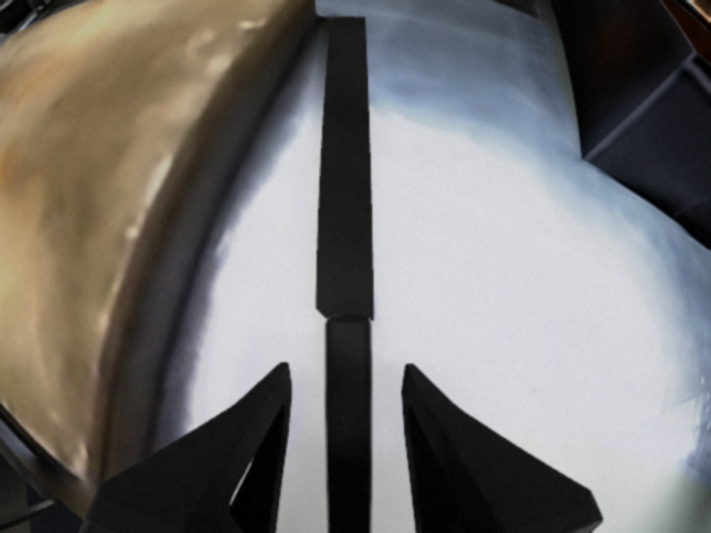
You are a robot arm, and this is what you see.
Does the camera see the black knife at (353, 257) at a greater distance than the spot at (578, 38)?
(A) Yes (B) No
B
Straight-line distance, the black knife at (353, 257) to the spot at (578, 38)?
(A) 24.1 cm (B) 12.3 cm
A
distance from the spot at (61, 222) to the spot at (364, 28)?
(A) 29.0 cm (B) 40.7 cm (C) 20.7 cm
C
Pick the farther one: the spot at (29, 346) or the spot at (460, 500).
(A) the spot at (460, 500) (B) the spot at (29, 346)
B
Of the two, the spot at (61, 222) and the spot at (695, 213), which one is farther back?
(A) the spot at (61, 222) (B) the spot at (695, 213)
B
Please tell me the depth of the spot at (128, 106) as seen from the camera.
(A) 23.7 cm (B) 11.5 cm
B
